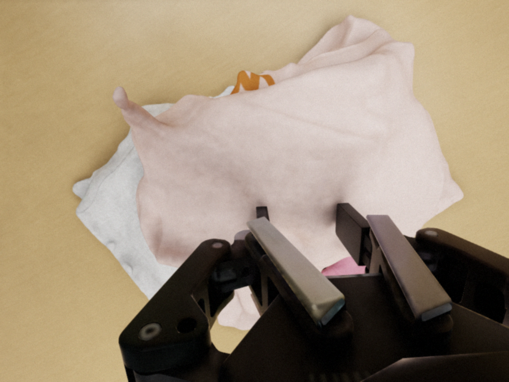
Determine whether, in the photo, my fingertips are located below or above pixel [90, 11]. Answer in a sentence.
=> The fingertips appear below pixel [90, 11] in the photo.
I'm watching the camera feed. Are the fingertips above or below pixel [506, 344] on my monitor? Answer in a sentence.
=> The fingertips appear above pixel [506, 344] in the image.
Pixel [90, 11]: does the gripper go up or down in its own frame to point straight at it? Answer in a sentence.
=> In gripper coordinates, pointing straight at pixel [90, 11] requires the gripper to move up.
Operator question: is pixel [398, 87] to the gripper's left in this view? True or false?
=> false
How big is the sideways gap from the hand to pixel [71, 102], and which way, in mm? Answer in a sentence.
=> The left-right offset of pixel [71, 102] with respect to the end effector is 201 mm left.
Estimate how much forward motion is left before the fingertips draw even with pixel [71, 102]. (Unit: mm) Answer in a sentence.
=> The forward offset of pixel [71, 102] from the gripper's fingertips along the gripper's pointing direction is 118 mm.
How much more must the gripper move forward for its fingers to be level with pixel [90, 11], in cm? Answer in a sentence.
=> The fingertips would draw even with pixel [90, 11] after a forward move of 12 cm.
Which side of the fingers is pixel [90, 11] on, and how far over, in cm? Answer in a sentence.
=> The side offset from the fingertips to pixel [90, 11] works out to 17 cm left.
